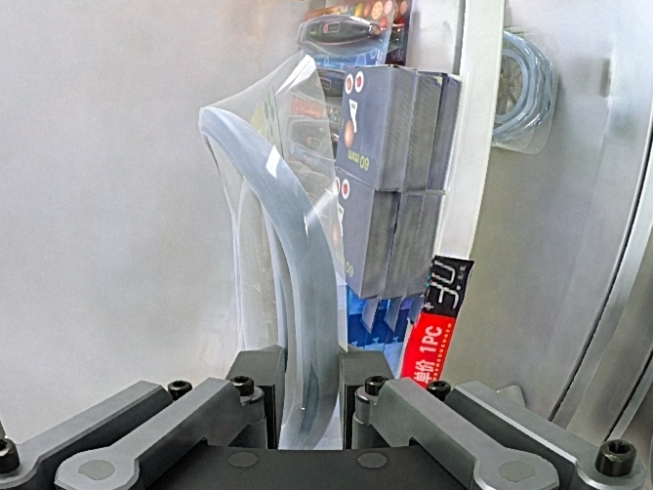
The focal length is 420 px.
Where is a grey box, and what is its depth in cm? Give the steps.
Position in the image: (429, 105)
Endpoints: (414, 195), (430, 75)
Size in the image = √((430 − 414)² + (195 − 75)²) = 121 px
Physical size ≈ 8.1 cm
Depth = focal length × physical size ÷ size in the image = 420 × 8.1 ÷ 121 = 28.1 cm
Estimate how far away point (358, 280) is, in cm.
29.4
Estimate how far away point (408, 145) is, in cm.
26.6
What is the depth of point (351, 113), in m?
0.307
